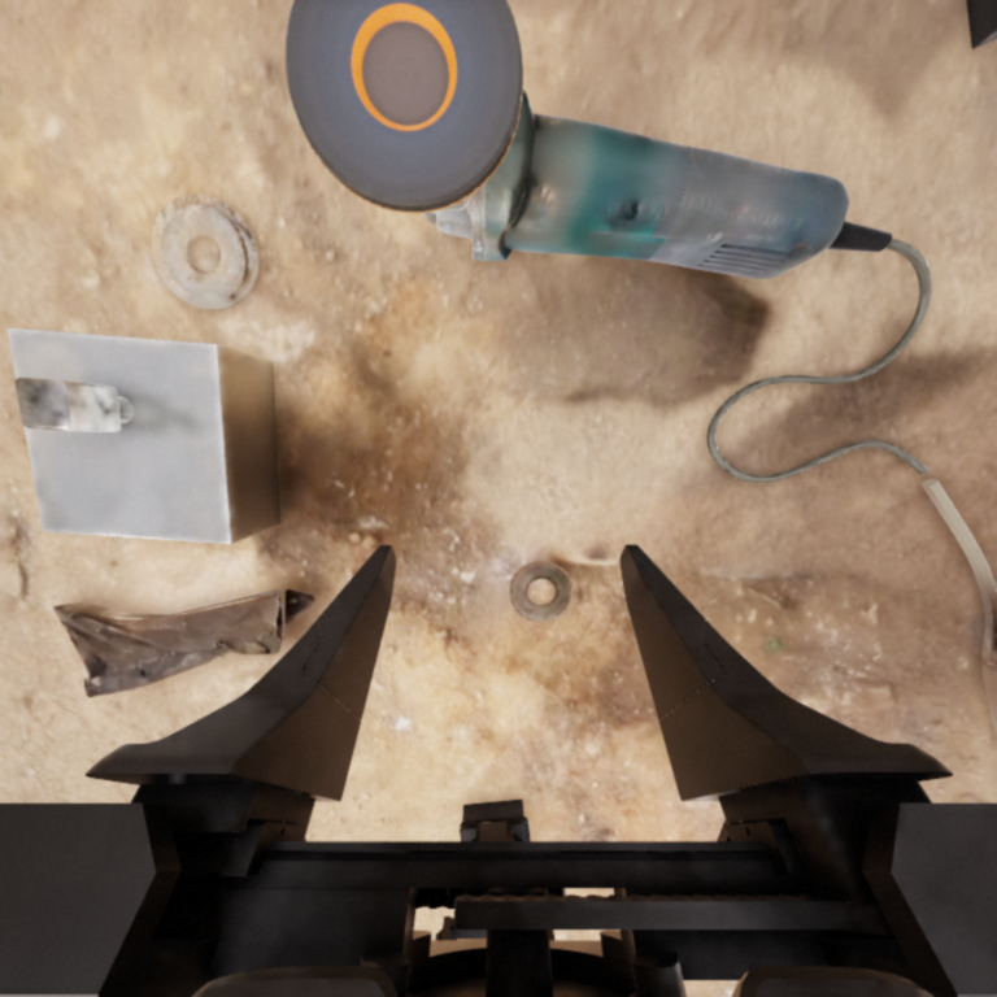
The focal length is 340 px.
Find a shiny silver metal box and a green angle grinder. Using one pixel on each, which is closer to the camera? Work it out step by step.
Shiny silver metal box: at (164, 421), depth: about 22.4 cm
Green angle grinder: at (458, 117), depth: about 16.0 cm
Depths: 16.0 < 22.4
Closer to the camera: green angle grinder
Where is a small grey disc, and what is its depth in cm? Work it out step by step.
Location: (543, 613)
Opposite edges: (510, 591), (572, 591)
Size in pixels = 572 - 510 = 62 px
True size: about 5.5 cm
Distance = focal length * true size / size in pixels = 340 * 5.5 / 62 = 30.2 cm
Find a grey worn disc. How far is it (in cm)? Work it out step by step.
Location: (234, 281)
Opposite edges: (169, 288), (241, 216)
Size in pixels = sqrt((241 - 169)^2 + (288 - 216)^2) = 102 px
True size: about 7.7 cm
Distance = focal length * true size / size in pixels = 340 * 7.7 / 102 = 25.7 cm
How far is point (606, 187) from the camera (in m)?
0.197
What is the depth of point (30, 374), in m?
0.218
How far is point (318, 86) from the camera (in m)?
0.156
